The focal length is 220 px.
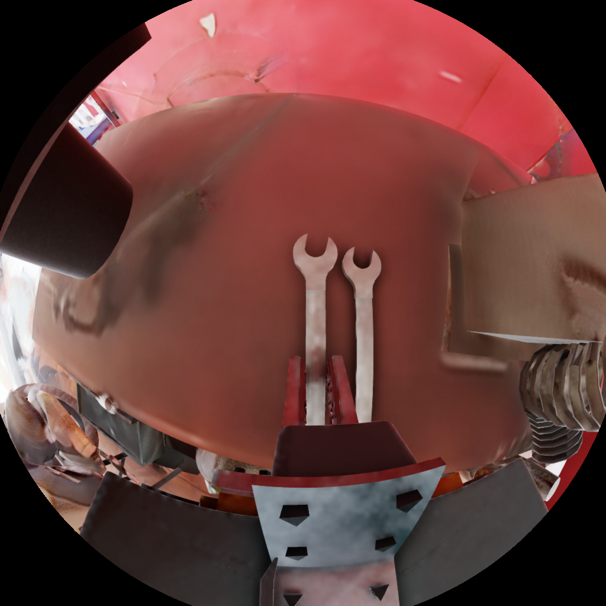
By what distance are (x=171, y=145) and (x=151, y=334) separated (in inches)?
8.81

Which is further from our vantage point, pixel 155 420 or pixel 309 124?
pixel 309 124

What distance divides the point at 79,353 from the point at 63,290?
9.7cm

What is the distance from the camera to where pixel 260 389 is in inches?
5.95

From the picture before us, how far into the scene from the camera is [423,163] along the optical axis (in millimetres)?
175

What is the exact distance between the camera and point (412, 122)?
186mm

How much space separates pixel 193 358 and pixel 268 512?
15.7cm

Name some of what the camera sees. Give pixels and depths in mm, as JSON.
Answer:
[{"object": "silver wrench", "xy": [313, 324], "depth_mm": 123}, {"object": "coiled hose", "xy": [542, 379], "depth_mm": 90}]

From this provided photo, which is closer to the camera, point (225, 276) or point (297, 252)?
point (297, 252)

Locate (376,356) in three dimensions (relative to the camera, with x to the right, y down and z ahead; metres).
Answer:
(0.053, 0.039, 0.152)

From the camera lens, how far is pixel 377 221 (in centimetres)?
16.6

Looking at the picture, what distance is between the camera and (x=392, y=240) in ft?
0.537

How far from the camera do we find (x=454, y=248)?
0.161 meters

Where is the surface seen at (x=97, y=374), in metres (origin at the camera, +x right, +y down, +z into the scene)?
(-0.218, 0.076, 0.155)

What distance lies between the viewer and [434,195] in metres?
0.169

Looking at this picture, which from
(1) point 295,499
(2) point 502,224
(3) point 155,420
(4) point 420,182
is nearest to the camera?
(1) point 295,499

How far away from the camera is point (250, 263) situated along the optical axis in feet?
0.538

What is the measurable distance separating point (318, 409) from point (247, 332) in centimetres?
7.5
